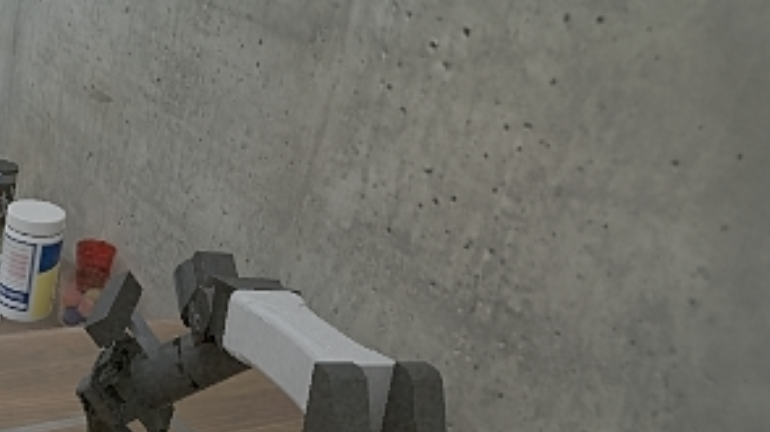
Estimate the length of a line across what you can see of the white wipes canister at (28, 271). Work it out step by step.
Physical span ≈ 22.6 cm
Edges: (23, 321), (37, 201)
Apparent span = sqrt((37 - 23)^2 + (321 - 201)^2) = 121 px
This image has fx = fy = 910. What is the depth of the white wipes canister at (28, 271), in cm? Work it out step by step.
Depth = focal length * physical span / apparent span = 910 * 22.6 / 121 = 170.0 cm
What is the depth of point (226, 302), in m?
0.77
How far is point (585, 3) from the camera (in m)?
1.00
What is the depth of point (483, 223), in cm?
112.1
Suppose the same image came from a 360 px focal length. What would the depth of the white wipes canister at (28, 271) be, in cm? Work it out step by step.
Depth = focal length * physical span / apparent span = 360 * 22.6 / 121 = 67.2 cm
